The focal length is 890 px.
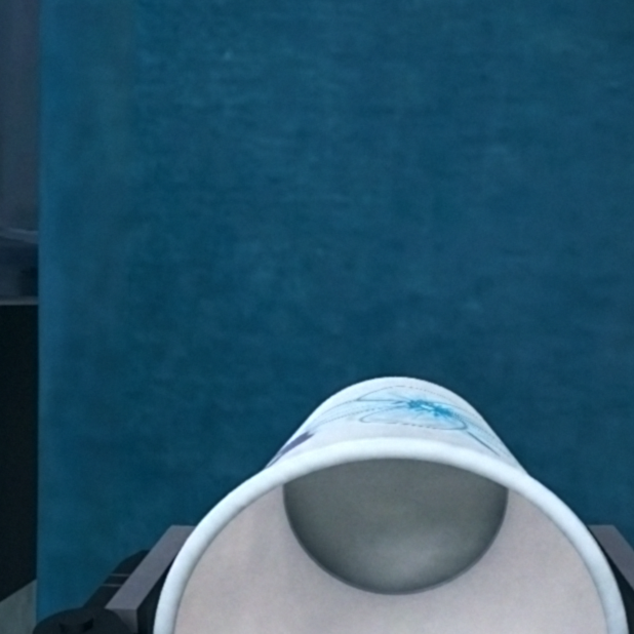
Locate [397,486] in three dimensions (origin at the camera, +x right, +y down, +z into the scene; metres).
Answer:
(0.019, 0.040, 0.207)

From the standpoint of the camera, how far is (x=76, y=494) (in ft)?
1.057

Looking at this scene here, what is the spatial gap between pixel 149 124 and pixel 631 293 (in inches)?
6.79

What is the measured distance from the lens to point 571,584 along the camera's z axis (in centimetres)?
15.3

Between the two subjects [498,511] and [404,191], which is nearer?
[498,511]

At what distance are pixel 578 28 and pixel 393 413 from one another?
0.613ft

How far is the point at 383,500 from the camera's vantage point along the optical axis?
208 millimetres

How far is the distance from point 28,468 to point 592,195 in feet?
1.001

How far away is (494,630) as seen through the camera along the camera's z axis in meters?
0.181

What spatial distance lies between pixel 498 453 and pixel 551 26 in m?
0.192

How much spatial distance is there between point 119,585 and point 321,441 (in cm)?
4.5

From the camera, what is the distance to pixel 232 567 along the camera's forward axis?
0.169 meters

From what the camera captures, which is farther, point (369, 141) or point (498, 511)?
point (369, 141)

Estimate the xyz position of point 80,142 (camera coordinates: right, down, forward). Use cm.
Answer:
(-8.1, -6.0, 31.9)

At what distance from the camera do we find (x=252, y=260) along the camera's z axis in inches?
12.18

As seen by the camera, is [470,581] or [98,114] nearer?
[470,581]

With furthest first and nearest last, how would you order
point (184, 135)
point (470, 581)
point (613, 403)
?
point (184, 135)
point (613, 403)
point (470, 581)

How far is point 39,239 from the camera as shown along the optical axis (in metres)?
0.324

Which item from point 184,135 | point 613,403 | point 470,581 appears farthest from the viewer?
point 184,135

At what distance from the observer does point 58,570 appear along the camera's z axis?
1.063 feet

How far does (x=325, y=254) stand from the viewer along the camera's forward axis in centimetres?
30.5

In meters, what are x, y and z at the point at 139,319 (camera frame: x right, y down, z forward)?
(-0.062, 0.001, 0.317)

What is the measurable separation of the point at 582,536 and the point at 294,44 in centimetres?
22.3
